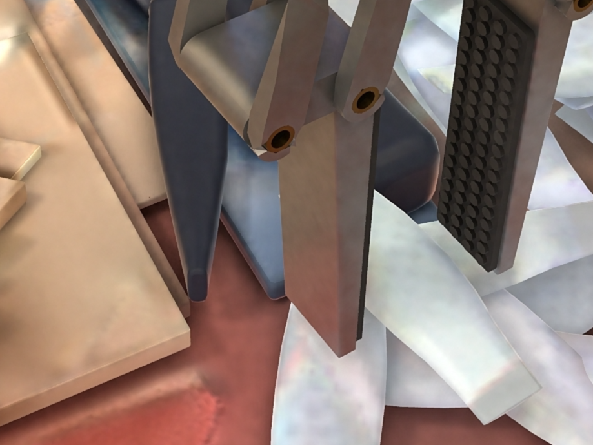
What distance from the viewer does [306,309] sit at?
0.39m

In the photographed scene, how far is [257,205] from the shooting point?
1.478ft

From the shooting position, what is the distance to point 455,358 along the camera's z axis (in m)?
0.38

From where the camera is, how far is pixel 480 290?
1.338ft

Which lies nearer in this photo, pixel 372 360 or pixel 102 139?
pixel 372 360

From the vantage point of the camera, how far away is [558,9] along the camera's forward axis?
336 mm

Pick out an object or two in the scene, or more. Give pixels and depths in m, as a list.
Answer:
- white strip [424, 300]: 0.391 m

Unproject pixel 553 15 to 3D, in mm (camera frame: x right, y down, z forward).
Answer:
(50, -40, 341)

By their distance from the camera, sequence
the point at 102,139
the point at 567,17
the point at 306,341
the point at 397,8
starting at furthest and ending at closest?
1. the point at 102,139
2. the point at 306,341
3. the point at 567,17
4. the point at 397,8

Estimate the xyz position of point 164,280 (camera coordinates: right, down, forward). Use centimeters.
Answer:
(-3.3, 1.4, 43.3)

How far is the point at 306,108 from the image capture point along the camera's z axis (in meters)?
0.31

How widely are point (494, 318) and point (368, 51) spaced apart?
0.390 ft

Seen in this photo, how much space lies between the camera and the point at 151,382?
1.390 ft

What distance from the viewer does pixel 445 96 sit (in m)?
0.46

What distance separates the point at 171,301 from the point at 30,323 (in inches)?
1.35

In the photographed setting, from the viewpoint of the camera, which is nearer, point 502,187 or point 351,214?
point 351,214

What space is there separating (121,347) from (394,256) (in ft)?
0.23
